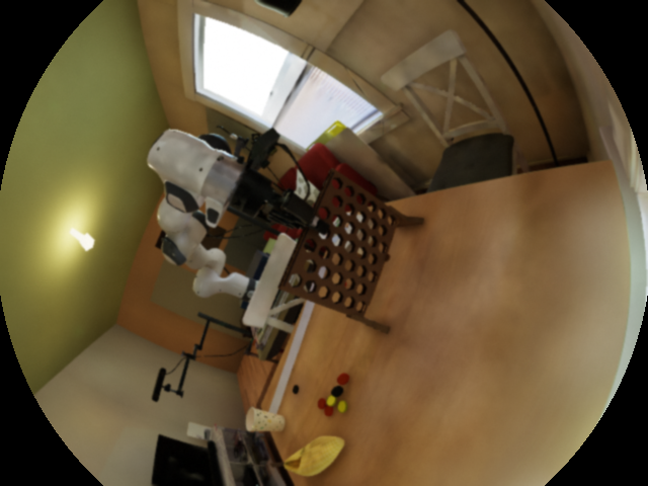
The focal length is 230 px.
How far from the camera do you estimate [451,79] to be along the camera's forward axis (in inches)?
23.96

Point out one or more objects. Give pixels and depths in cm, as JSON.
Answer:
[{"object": "brown game rack", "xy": [300, 249], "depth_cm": 40.6}, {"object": "white paper strip", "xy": [305, 315], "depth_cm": 79.8}, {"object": "white chair", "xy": [474, 162], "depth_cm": 72.2}, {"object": "white paper cup", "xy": [273, 421], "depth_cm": 54.8}]

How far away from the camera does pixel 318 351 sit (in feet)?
2.04

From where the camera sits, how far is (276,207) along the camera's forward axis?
357mm

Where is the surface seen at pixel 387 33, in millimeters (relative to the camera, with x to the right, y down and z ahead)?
(269, -888, 641)

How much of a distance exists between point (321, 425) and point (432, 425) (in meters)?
0.32

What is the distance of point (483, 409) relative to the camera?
0.20m

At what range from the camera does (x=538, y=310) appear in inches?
8.04

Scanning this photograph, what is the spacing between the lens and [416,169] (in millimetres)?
1533

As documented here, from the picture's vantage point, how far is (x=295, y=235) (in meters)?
2.17

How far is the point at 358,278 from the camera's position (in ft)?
1.50

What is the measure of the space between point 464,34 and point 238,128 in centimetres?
192.2

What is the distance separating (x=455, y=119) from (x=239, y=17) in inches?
50.18

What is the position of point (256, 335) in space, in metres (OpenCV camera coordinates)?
(-0.357, 0.491, 1.093)

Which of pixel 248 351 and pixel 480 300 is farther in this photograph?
pixel 248 351

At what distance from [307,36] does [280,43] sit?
16.2 cm

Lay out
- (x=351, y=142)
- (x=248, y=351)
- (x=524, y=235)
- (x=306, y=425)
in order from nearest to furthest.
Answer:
1. (x=524, y=235)
2. (x=306, y=425)
3. (x=248, y=351)
4. (x=351, y=142)
